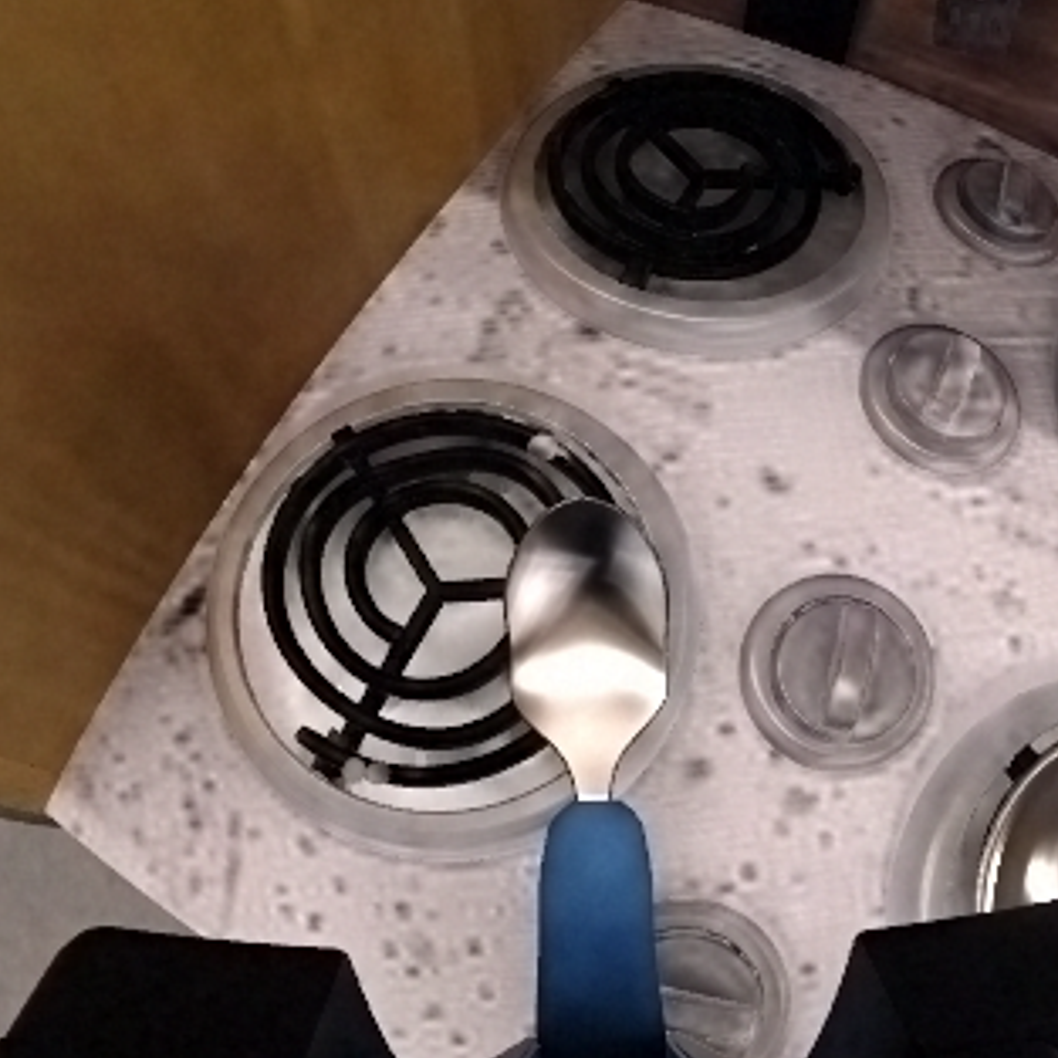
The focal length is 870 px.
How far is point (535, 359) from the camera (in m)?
0.258
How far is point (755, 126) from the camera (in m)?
0.272
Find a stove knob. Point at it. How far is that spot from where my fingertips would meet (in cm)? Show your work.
Where the fingertips would meet: at (596, 1053), depth ≈ 13.9 cm
Stove knob: at (839, 684), depth ≈ 20.3 cm
Forward = object depth − fingertip depth = 20.3 − 13.9 = 6.4 cm
Right of the fingertips ≈ 5.7 cm
Down from the fingertips ≈ -5.9 cm
Straight-line distance = √(forward² + right² + down²) = √(6.4² + 5.7² + (-5.9)²) = 10.4 cm
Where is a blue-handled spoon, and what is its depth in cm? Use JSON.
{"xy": [589, 579], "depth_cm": 15.7}
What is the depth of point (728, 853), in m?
0.206
